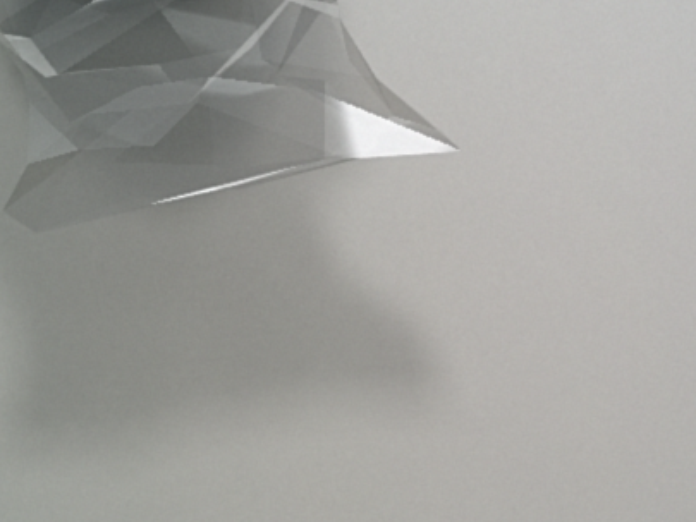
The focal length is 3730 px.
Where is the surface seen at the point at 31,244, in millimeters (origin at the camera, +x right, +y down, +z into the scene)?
(-27, -1, 323)

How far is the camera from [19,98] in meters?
0.330

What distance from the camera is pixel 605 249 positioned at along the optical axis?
326 millimetres

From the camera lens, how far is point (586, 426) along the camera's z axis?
317 mm

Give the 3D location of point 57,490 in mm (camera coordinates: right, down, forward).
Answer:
(-24, 19, 311)

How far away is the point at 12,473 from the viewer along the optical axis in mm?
312

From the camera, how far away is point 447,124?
33.1 cm

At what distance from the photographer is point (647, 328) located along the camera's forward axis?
1.056ft

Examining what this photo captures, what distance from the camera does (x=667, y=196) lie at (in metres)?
0.329

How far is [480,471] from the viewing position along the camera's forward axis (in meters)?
0.314

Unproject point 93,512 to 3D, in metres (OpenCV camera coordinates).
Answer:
(-0.021, 0.021, 0.310)

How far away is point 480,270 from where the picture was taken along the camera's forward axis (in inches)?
12.75
